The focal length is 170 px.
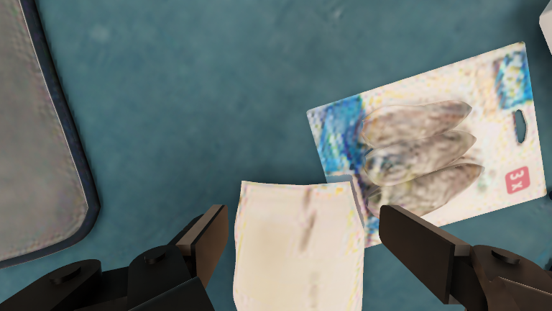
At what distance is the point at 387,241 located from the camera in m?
0.087

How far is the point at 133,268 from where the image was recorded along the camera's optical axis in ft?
0.145

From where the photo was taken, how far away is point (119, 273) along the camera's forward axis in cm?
4.9

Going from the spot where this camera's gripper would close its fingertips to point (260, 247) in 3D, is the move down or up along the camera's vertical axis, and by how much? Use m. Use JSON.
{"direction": "down", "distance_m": 0.028}

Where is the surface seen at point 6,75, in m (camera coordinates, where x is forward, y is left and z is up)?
(0.125, 0.204, 0.060)

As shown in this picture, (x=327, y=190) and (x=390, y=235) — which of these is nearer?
(x=390, y=235)

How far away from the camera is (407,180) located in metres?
0.123

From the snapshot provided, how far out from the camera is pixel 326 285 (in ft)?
0.387

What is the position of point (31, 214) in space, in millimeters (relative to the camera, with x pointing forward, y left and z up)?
(137, 202, -48)

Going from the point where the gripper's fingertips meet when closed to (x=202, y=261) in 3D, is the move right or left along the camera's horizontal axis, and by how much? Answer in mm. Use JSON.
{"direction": "left", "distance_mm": 43}

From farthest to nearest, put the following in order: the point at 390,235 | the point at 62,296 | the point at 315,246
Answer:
the point at 315,246
the point at 390,235
the point at 62,296

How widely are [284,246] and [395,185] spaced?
0.094 metres

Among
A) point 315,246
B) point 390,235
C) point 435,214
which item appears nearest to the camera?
point 390,235

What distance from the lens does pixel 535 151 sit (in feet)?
0.436

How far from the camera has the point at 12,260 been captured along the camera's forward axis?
14.1cm

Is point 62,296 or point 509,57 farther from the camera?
point 509,57

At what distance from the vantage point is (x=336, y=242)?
0.388 feet

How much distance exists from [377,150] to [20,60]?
275 mm

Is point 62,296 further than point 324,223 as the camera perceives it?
No

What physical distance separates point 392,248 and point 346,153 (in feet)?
0.229

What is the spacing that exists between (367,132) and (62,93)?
0.234 metres

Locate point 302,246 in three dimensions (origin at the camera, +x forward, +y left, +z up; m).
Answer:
(0.115, -0.019, -0.063)

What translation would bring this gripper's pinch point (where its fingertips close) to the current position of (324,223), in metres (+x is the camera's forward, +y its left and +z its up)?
(0.019, -0.019, -0.012)

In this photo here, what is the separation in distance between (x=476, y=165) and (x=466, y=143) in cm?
2.2

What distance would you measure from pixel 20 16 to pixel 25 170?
115 millimetres

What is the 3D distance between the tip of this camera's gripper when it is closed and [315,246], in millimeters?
34

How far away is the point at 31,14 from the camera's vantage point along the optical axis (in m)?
0.120
